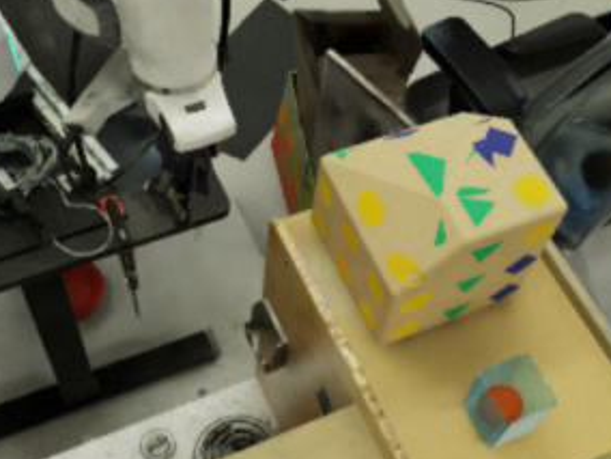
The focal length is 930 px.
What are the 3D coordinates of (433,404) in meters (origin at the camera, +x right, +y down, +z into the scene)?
(0.133, 0.181, 0.963)

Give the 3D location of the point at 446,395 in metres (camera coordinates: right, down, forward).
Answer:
(0.147, 0.173, 0.969)

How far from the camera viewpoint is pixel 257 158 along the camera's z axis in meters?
2.361

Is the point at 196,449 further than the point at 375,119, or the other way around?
the point at 196,449

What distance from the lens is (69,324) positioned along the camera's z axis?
1.659 metres

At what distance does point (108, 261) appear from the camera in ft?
7.112

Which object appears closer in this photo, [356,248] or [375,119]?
[356,248]

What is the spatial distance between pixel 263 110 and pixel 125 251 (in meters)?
1.160

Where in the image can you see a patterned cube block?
(461, 235)

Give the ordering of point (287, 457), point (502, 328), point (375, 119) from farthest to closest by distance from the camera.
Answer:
point (375, 119), point (502, 328), point (287, 457)

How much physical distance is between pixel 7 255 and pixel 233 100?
47.17 inches

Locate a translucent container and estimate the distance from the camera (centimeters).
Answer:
(495, 434), 90.8 centimeters

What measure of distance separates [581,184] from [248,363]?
0.817m

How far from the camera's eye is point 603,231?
7.624 ft

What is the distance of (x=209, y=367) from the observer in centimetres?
204.6

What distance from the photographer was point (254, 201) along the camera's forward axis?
229.1cm

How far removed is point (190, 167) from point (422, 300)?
29.2 centimetres

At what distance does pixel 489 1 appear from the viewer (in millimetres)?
2721

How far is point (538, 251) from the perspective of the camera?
37.33 inches
